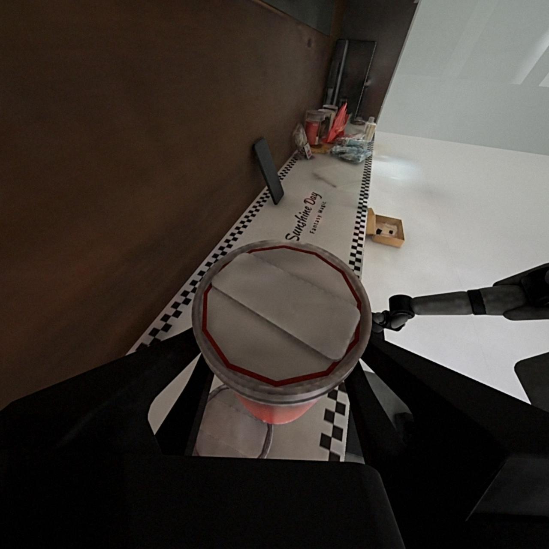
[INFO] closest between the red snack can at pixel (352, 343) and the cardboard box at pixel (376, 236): red snack can
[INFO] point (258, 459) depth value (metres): 0.030
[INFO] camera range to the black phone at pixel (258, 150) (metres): 0.494
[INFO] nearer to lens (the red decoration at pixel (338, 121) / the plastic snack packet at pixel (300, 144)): plastic snack packet
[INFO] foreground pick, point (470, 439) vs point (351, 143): point (470, 439)
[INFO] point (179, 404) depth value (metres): 0.082
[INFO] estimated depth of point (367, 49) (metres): 1.034
